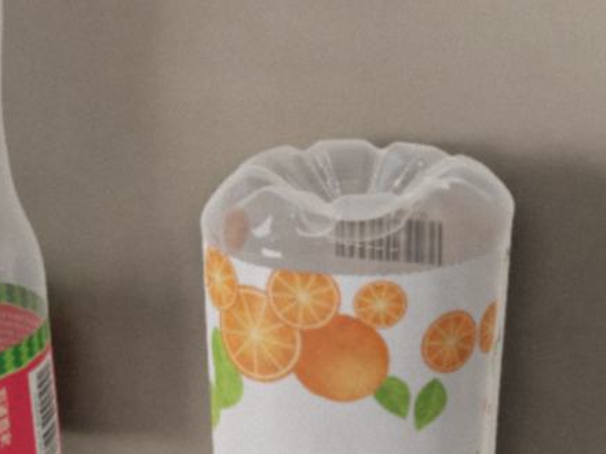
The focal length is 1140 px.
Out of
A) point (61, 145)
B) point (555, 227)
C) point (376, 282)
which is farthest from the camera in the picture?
point (61, 145)

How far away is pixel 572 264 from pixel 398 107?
0.181 ft

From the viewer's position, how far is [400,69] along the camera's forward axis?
0.270 m

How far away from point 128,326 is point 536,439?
4.43 inches

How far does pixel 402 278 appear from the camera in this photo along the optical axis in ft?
0.721

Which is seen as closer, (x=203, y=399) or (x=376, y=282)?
(x=376, y=282)

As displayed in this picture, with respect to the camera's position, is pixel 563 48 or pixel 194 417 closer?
pixel 563 48

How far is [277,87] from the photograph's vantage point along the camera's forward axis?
0.279 m

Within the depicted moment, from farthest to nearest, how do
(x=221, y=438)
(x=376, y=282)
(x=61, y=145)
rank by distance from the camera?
(x=61, y=145)
(x=221, y=438)
(x=376, y=282)

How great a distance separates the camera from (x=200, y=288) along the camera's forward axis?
0.302m

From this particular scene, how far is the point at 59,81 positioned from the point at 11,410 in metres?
0.086

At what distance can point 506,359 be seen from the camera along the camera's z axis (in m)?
0.284

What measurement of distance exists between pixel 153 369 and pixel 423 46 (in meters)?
0.117

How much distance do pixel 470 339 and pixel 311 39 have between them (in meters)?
0.086

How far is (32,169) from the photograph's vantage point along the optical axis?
0.305 m

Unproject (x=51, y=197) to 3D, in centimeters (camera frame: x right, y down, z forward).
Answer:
(-6.8, -0.8, 30.6)

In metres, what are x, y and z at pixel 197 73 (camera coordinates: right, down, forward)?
(-0.026, -0.038, 0.284)

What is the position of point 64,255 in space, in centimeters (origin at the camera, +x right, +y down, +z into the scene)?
(-6.6, 0.8, 31.1)

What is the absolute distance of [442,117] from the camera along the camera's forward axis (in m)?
0.270

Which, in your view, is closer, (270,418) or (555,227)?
(270,418)

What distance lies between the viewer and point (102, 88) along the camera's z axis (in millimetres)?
292

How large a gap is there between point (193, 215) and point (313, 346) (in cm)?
8.1

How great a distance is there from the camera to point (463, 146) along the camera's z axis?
0.271 m
